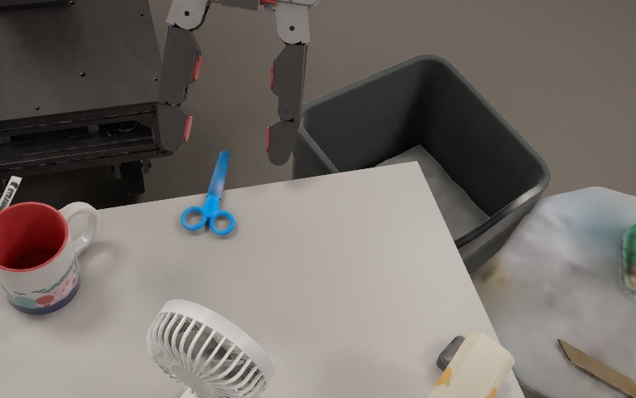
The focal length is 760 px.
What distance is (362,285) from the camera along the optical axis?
86.0cm

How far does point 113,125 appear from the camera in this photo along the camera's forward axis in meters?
1.70

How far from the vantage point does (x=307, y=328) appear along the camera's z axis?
0.82 m

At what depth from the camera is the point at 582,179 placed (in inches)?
82.35

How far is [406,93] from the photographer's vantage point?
4.719 ft

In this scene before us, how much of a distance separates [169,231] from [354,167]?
71.3 cm

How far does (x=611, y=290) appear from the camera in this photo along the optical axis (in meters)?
1.23

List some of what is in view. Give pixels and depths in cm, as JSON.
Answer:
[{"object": "white desk fan", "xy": [222, 364], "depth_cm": 58.5}, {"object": "white mug", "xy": [33, 250], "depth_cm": 82.7}, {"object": "cream box", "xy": [481, 361], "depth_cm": 69.3}, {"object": "blue scissors", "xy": [216, 195], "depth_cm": 89.8}]

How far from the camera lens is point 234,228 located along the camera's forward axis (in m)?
0.88

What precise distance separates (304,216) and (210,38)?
4.767 feet

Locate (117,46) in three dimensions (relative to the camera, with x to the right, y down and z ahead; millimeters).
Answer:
(-427, -325, 1609)

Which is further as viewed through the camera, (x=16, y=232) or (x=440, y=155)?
(x=440, y=155)

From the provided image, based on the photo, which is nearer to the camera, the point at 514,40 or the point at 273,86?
the point at 273,86

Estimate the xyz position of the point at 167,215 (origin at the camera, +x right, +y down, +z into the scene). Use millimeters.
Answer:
(-176, 19, 884)

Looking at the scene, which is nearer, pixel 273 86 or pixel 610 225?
pixel 273 86

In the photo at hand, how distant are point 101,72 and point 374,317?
96.7 cm

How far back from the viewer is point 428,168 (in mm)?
1481

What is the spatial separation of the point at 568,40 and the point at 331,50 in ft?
2.55
